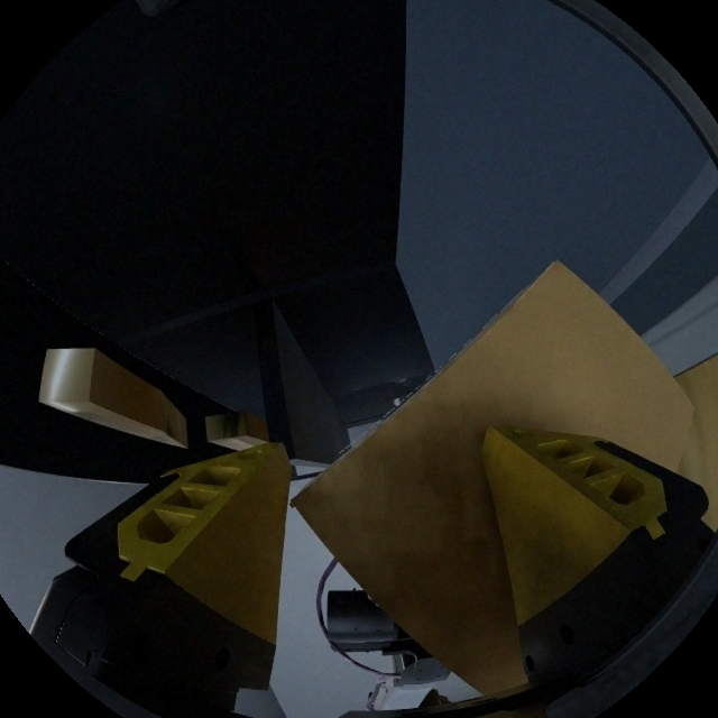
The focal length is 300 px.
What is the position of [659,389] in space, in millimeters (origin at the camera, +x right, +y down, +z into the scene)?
(151, 15, 93)

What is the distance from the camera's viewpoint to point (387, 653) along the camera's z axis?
182 millimetres

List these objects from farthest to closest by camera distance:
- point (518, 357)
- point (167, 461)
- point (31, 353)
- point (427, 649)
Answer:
point (167, 461) > point (31, 353) > point (518, 357) > point (427, 649)

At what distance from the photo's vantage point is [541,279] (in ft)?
0.411

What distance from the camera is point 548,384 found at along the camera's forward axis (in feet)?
0.333

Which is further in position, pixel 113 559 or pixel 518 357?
pixel 518 357

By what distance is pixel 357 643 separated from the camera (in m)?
0.188

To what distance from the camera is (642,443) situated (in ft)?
0.276

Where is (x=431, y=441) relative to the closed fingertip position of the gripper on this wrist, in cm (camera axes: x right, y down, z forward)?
(1.6, -0.1, 0.5)

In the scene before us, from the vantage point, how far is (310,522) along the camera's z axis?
0.086 m

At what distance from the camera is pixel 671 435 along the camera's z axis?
8.2cm

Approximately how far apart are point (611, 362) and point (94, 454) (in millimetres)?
905

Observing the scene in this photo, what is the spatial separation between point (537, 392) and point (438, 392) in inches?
1.63

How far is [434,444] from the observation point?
9.6 cm

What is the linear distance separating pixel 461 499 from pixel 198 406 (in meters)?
1.278

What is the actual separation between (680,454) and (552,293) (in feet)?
0.361

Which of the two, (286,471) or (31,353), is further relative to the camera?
(31,353)

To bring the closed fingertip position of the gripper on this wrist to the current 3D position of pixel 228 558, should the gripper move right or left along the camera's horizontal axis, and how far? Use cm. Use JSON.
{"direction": "left", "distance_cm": 3.6}

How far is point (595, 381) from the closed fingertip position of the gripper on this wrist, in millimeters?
96

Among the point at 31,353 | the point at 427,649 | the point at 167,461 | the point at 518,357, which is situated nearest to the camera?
the point at 427,649

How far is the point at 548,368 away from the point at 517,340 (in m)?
0.018

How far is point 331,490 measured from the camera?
91 mm

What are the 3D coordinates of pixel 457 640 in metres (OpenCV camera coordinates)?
(0.033, 0.093, 0.063)

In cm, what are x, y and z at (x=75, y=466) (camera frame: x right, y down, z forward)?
(-65.4, 24.7, 42.6)

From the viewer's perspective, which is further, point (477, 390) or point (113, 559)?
point (477, 390)

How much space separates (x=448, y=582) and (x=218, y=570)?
0.234ft

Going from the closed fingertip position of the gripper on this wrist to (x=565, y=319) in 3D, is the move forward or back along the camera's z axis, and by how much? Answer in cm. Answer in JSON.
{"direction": "forward", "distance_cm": 2.3}
